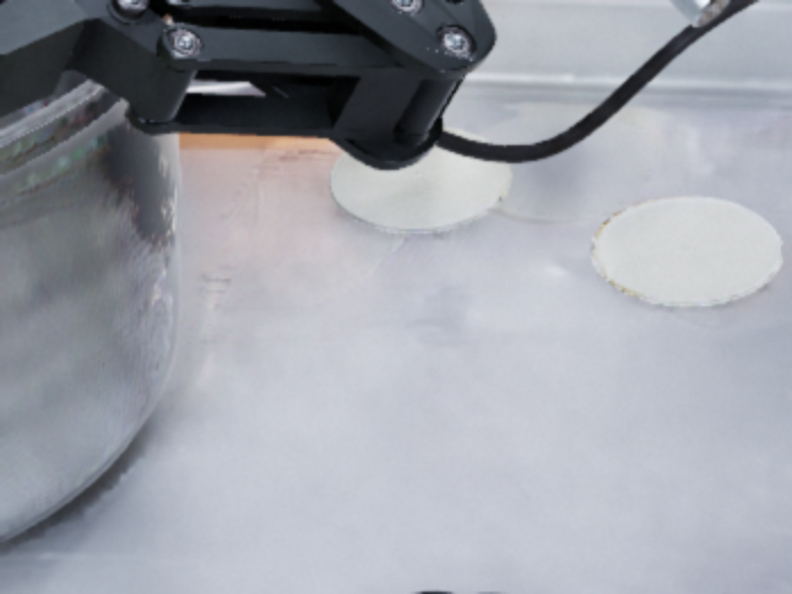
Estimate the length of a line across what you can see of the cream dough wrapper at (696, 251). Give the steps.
Real span ≈ 4.7 cm
Edges: (590, 251), (782, 251)
Span in pixels = 782 - 590 = 192 px
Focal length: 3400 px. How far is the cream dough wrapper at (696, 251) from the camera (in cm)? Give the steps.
Depth = focal length · real span / span in pixels = 3400 · 4.7 / 192 = 83.2 cm
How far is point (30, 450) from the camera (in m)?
0.727
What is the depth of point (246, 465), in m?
0.766
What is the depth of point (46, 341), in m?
0.714
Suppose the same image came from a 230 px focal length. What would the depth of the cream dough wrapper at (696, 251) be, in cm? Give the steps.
Depth = focal length · real span / span in pixels = 230 · 4.7 / 192 = 5.6 cm
